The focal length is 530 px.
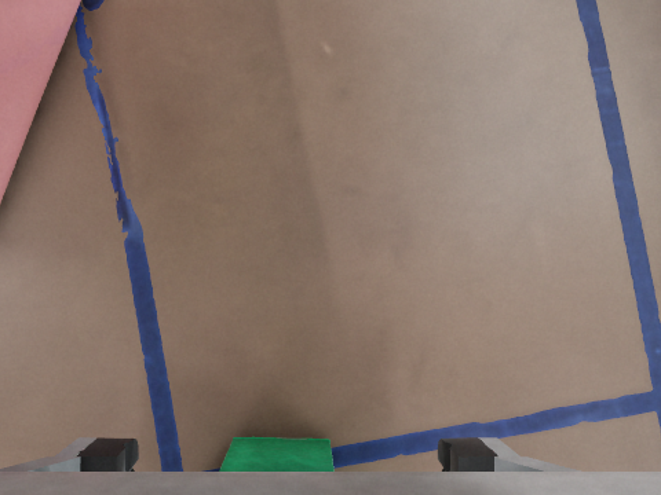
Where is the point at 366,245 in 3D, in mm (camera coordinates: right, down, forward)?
(17, -1, 258)

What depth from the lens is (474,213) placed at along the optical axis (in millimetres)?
263

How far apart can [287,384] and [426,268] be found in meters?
0.087

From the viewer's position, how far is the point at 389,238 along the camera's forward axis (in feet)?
0.851

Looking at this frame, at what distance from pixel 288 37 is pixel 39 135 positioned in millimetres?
130

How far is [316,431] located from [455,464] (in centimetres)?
13.7

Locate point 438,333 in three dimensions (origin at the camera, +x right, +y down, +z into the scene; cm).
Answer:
(5.1, 4.1, 25.9)

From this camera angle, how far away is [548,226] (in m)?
0.265

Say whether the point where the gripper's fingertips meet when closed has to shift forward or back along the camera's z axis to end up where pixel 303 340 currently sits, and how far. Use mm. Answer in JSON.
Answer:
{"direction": "forward", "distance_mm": 115}

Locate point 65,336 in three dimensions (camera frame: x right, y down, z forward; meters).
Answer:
(-0.127, 0.042, 0.246)

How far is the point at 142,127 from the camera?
0.830 ft

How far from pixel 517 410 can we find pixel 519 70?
0.165 meters

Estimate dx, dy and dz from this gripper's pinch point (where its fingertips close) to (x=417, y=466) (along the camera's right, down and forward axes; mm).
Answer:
(52, 47, 116)

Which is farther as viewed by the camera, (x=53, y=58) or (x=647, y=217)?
(x=647, y=217)

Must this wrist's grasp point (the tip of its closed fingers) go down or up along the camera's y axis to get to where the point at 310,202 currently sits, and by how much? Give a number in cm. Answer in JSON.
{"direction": "up", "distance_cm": 7.9}

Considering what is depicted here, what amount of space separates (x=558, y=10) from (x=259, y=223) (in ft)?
0.593

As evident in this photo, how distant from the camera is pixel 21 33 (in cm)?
20.9

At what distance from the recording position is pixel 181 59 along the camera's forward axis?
25.6 centimetres

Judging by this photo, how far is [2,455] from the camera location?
0.792 feet

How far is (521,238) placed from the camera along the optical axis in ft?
0.867

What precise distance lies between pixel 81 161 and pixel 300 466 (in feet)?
0.569

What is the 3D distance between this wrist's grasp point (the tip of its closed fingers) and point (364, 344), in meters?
0.121

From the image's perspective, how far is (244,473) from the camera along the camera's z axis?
0.087m
